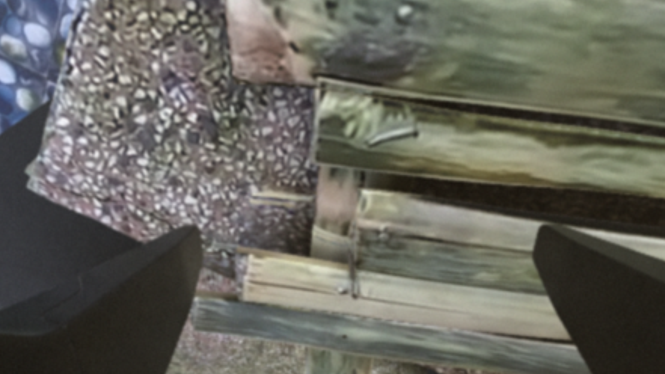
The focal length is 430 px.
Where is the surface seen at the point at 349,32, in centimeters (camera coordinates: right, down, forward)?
(0.4, -4.1, 11.6)

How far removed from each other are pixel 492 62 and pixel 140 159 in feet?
0.421

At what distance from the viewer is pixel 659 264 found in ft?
0.269

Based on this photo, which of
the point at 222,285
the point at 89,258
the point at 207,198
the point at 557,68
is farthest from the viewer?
the point at 222,285

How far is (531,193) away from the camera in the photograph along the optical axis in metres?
0.178

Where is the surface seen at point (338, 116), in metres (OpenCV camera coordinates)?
(0.001, -0.020, 0.128)

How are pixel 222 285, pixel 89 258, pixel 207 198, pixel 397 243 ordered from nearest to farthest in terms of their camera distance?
1. pixel 397 243
2. pixel 207 198
3. pixel 89 258
4. pixel 222 285

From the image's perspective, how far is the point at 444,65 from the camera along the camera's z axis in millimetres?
121

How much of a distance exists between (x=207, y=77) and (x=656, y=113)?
0.140 m

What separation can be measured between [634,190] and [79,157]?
0.198m

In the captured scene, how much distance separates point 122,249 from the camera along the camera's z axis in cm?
28.2

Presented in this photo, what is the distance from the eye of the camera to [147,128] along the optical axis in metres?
0.159

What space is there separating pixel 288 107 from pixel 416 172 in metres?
0.053

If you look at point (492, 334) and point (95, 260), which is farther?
point (95, 260)

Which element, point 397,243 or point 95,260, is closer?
point 397,243

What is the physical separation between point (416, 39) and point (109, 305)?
3.81 inches

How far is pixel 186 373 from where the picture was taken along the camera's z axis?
59.3 cm

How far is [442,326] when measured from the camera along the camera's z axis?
0.178 meters

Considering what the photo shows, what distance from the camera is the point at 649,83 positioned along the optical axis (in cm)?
12.3

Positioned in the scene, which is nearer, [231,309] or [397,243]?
[397,243]

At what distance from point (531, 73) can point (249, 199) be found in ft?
0.364

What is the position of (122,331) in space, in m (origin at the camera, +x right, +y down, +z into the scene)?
(-0.037, 0.025, 0.071)

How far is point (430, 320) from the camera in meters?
0.174
